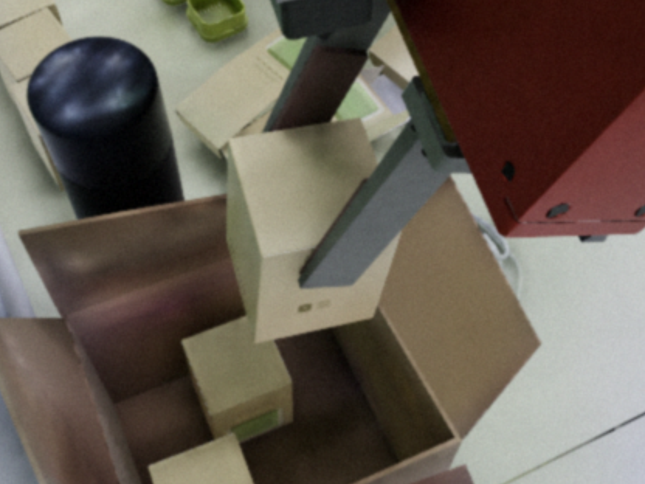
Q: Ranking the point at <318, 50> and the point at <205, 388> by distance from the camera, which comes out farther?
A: point at <205, 388>
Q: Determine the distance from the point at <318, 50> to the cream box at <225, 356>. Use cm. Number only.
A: 25.9
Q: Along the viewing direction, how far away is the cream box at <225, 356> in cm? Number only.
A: 50.3
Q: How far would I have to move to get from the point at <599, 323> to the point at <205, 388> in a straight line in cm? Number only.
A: 27.5
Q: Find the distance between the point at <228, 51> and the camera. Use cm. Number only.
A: 70.9
